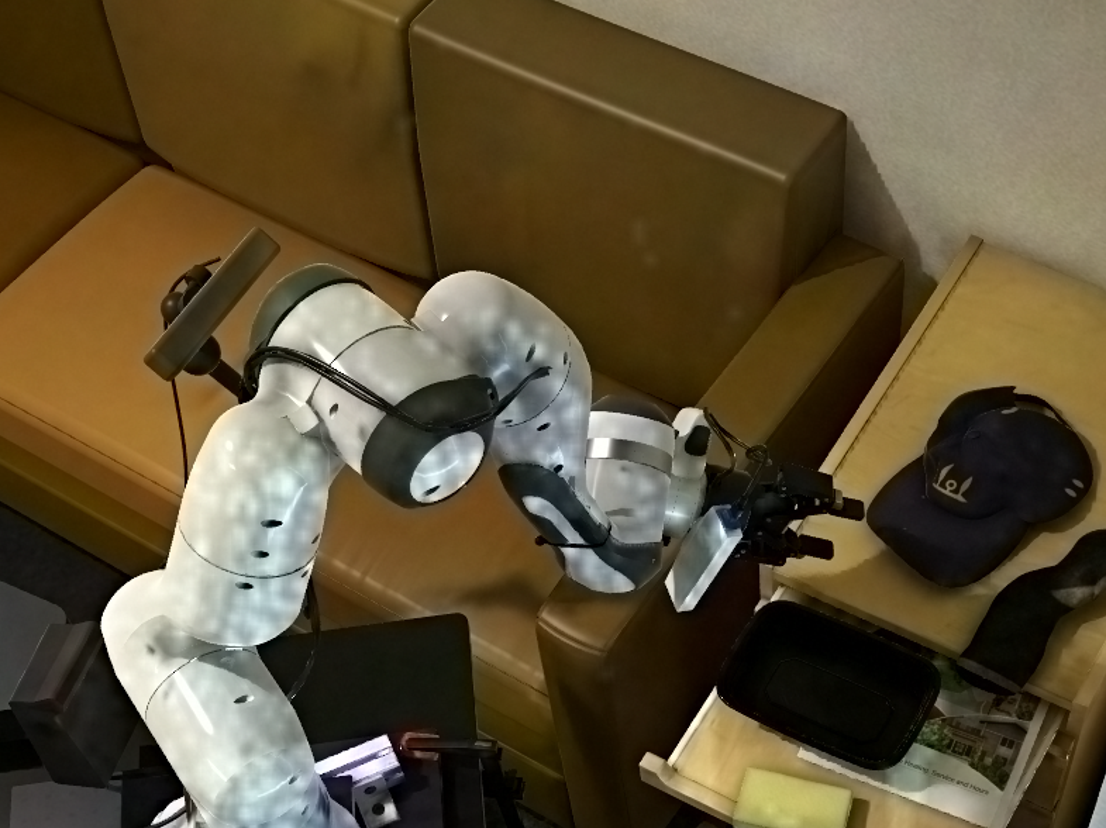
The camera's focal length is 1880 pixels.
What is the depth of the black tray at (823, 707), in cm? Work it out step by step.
True size ≈ 22.4 cm
Edge pixels: (735, 641), (922, 726)
Apparent size = sqrt((922 - 735)^2 + (726 - 641)^2) = 205 px
Distance = focal length * true size / apparent size = 1880 * 22.4 / 205 = 205.4 cm
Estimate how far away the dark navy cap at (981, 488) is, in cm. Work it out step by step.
True size ≈ 15.4 cm
Edge pixels: (929, 437), (1025, 532)
Apparent size = sqrt((1025 - 929)^2 + (532 - 437)^2) = 135 px
Distance = focal length * true size / apparent size = 1880 * 15.4 / 135 = 214.5 cm
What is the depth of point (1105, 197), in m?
2.16
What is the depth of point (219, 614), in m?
1.46
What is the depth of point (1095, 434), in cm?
216.8
